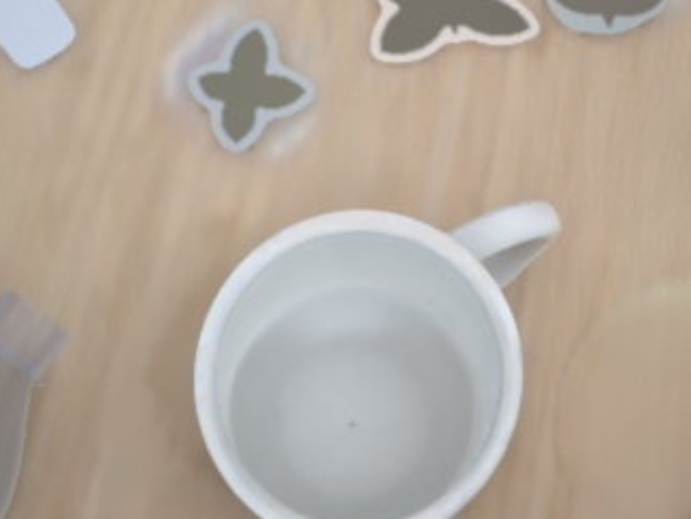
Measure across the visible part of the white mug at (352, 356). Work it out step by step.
True span ≈ 9.1 cm
Edges: (204, 322), (522, 395)
Apparent span = sqrt((522 - 204)^2 + (395 - 322)^2) = 326 px
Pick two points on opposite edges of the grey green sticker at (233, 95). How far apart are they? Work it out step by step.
True span ≈ 3.4 cm
Edges: (209, 115), (279, 61)
Apparent span = sqrt((279 - 209)^2 + (115 - 61)^2) = 88 px
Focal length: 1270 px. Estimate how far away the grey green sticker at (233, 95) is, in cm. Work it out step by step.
Depth = focal length * true span / apparent span = 1270 * 3.4 / 88 = 49.1 cm
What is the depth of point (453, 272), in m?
0.376
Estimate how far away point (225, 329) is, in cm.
35.9
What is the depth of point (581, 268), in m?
0.482
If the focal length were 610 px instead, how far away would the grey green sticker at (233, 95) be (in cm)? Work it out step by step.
Depth = focal length * true span / apparent span = 610 * 3.4 / 88 = 23.6 cm
